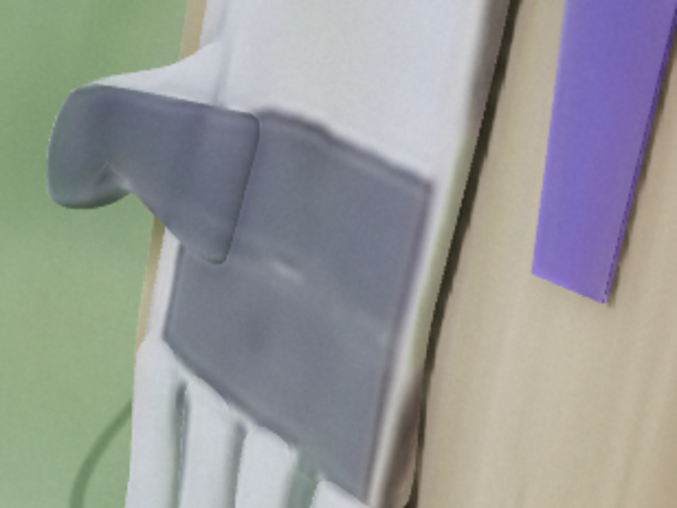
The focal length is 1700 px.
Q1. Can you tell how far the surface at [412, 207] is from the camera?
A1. 381 millimetres

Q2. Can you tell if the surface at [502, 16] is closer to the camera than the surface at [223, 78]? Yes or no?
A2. Yes

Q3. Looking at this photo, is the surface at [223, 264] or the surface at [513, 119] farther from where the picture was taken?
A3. The surface at [223, 264]

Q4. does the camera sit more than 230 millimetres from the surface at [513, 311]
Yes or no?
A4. Yes

